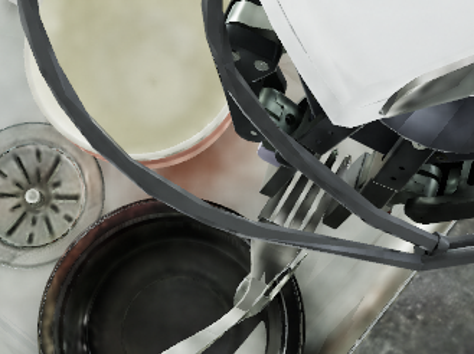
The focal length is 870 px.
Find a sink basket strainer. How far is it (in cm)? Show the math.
Location: (22, 186)
Opposite edges: (31, 143), (31, 247)
Span in the image = 247 - 143 = 104 px
Actual span ≈ 8.2 cm
Depth = focal length · actual span / span in the image = 870 · 8.2 / 104 = 68.6 cm
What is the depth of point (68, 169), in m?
0.676
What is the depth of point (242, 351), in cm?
63.3
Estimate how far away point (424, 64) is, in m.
0.174
